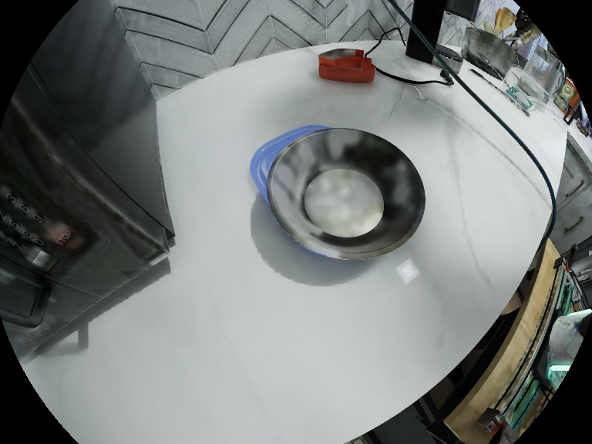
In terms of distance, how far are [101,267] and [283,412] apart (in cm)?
17.9

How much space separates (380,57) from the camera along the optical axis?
0.381 m

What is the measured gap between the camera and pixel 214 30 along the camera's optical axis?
0.301 metres

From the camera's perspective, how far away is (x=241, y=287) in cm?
17.0

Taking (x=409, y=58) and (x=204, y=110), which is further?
(x=409, y=58)

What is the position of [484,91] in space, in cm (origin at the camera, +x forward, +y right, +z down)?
(32.7, 49.3, -34.2)

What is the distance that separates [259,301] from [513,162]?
42.9 centimetres

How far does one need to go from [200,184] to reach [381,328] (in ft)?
0.763

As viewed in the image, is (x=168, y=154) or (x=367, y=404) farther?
(x=168, y=154)

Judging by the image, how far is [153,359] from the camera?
14.0 cm

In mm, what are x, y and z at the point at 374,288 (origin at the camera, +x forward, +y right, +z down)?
(161, 64, 54)

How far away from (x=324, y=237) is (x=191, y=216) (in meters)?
0.139

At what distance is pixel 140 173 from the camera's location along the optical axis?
0.516ft

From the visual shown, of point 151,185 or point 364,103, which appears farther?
point 364,103

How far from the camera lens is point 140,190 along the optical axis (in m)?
0.143

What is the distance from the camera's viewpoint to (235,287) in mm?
170

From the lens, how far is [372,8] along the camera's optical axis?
0.362 metres
